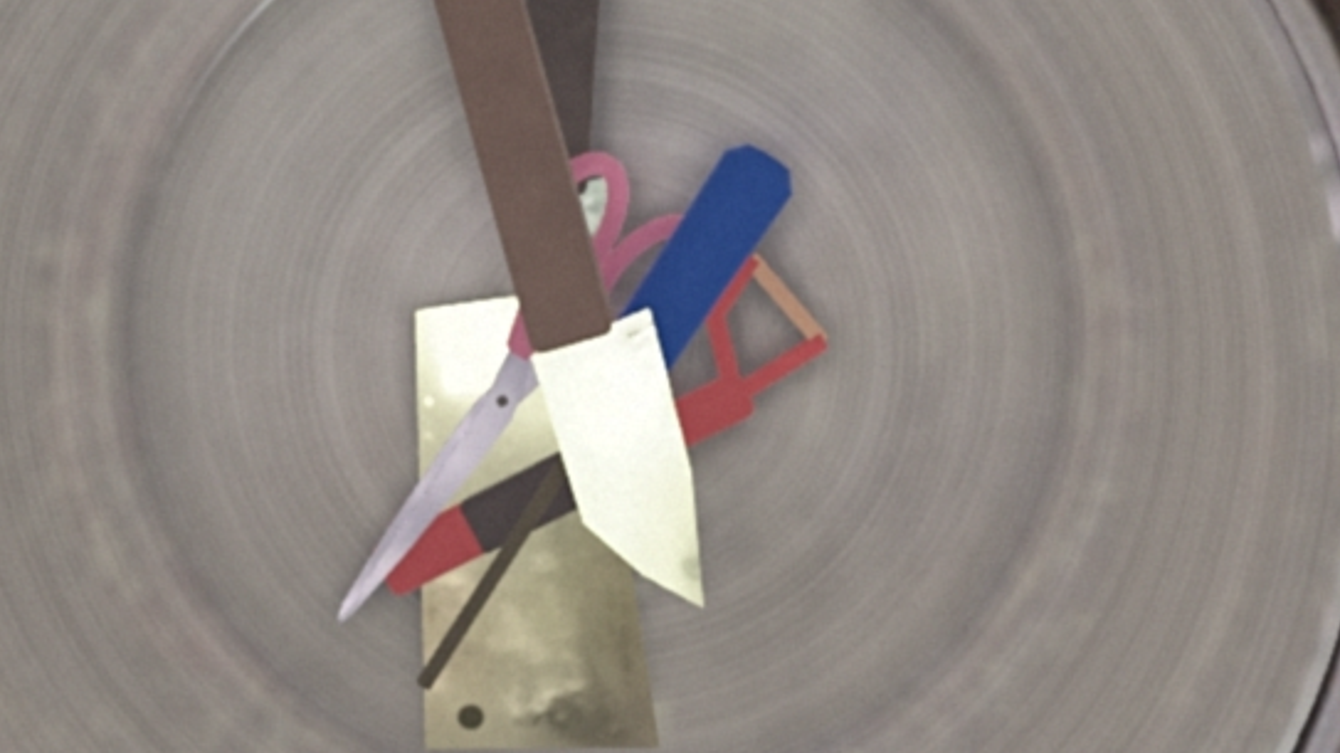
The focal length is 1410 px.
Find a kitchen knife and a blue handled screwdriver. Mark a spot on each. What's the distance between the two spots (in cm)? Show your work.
Kitchen knife: at (497, 43), depth ≈ 46.4 cm
Blue handled screwdriver: at (729, 191), depth ≈ 47.4 cm
Gap in the image plane ≈ 9.0 cm
Depth gap = 47.4 - 46.4 = 1.0 cm
Distance = √(gap in the image plane² + depth gap²) = √(9.0² + 1.0²) = 9.1 cm
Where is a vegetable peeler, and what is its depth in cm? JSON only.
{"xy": [739, 393], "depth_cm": 49.7}
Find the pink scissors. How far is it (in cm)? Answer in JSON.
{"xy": [477, 430], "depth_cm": 49.1}
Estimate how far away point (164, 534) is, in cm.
50.5
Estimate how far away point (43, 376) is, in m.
0.470
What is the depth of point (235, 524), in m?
0.510
